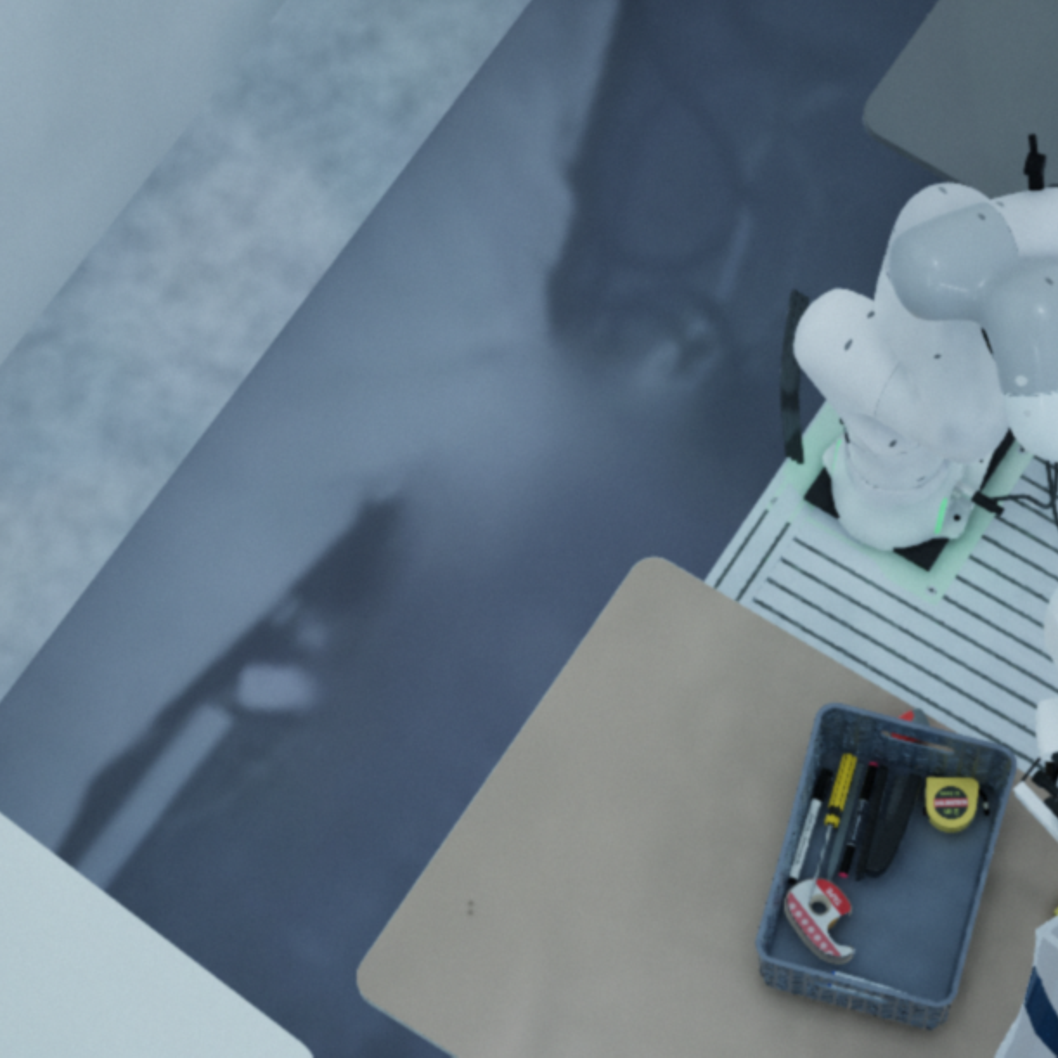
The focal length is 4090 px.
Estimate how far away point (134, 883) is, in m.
5.399
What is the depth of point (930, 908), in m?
4.447
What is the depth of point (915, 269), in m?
4.116
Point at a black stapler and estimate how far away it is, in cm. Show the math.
Position in the image: (880, 844)
Edges: (875, 877), (900, 776)
Apparent size = √((900 - 875)² + (877 - 776)²) = 104 px
Real size ≈ 11.7 cm
Depth = focal length × real size / apparent size = 4090 × 11.7 / 104 = 460.1 cm
